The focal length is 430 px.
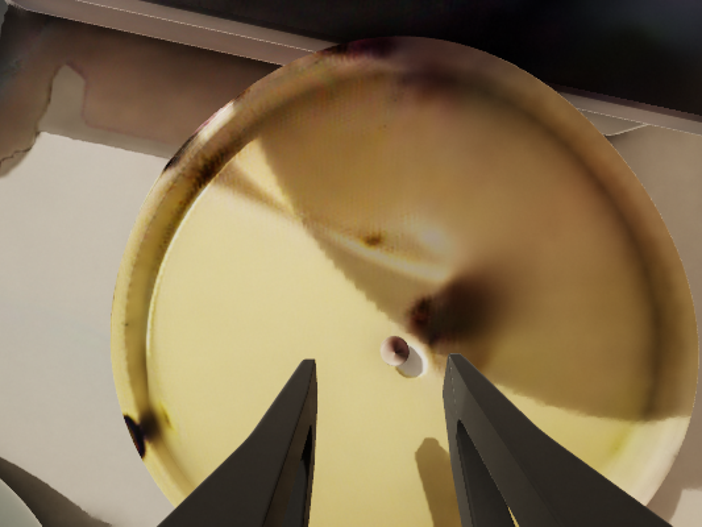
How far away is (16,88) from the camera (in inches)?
9.64

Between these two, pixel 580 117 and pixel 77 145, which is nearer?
pixel 580 117

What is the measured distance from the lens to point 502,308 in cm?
15.6

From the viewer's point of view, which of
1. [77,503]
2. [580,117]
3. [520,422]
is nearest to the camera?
[520,422]

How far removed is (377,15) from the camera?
0.159 meters

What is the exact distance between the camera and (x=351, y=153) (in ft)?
0.504

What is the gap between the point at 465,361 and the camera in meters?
0.096

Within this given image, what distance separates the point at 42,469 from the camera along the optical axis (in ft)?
0.889

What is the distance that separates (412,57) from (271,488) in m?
0.135

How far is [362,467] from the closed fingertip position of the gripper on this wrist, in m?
0.075

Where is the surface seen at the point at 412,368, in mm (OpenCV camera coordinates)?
(23, 38, 157)

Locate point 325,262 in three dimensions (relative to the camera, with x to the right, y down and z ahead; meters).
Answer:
(-0.009, 0.000, 0.156)

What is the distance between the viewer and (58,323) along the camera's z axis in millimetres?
260

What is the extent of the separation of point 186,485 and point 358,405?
0.073 meters

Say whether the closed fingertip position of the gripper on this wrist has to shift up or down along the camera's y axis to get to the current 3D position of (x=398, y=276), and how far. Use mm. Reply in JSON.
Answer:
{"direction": "up", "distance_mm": 23}

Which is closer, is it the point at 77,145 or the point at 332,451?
the point at 332,451

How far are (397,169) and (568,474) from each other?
0.114 meters

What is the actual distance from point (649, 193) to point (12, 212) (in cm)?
36.6

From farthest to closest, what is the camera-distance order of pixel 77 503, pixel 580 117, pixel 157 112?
pixel 77 503
pixel 157 112
pixel 580 117

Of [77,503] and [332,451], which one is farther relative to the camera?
[77,503]

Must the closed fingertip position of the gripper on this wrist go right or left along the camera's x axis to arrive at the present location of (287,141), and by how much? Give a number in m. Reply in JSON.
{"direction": "left", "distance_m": 0.030}

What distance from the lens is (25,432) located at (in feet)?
0.881

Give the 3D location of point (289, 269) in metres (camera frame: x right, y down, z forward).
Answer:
(-0.022, 0.002, 0.157)

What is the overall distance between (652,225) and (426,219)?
0.251 ft

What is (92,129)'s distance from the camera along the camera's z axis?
24.7cm

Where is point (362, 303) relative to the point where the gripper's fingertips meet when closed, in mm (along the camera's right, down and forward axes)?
(-3, -13, 49)

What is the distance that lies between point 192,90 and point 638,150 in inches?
9.90
